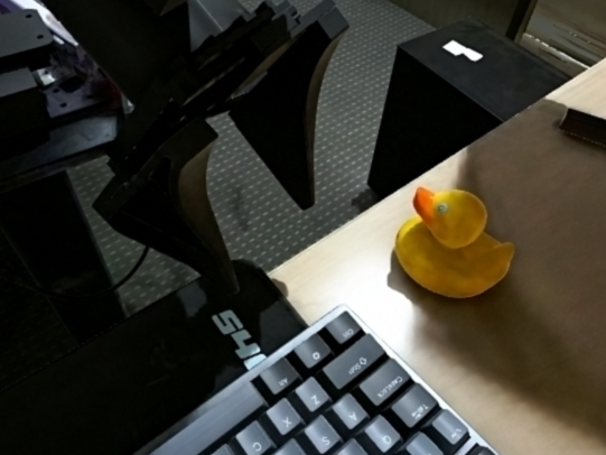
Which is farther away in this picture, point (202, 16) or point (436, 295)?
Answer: Point (436, 295)
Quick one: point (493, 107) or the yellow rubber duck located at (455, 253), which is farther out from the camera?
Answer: Point (493, 107)
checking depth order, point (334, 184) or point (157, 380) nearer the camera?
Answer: Point (157, 380)
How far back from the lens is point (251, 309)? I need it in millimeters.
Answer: 336 mm
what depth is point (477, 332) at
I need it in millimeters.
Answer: 340 mm
